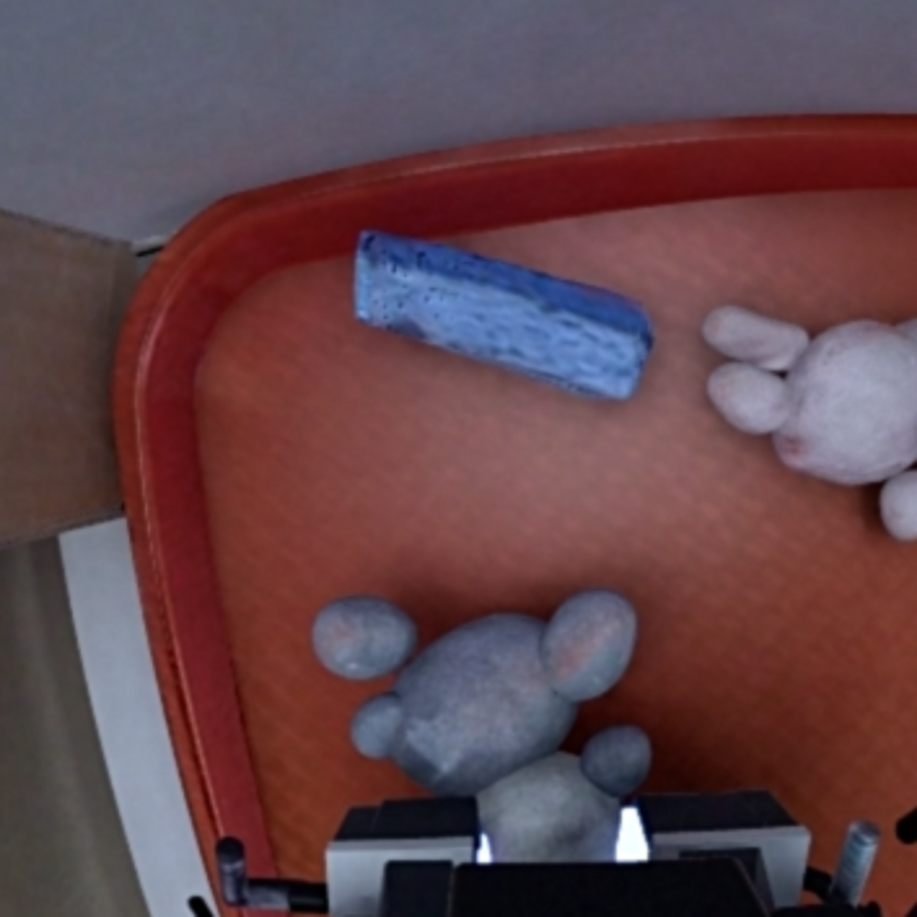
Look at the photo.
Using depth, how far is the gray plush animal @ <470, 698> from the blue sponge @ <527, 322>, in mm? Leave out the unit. 78
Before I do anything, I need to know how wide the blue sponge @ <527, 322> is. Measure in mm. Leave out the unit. 22
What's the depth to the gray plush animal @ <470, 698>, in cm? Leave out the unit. 15.5
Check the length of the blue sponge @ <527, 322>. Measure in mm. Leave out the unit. 65
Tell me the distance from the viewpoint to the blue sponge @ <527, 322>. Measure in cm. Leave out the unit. 16.8
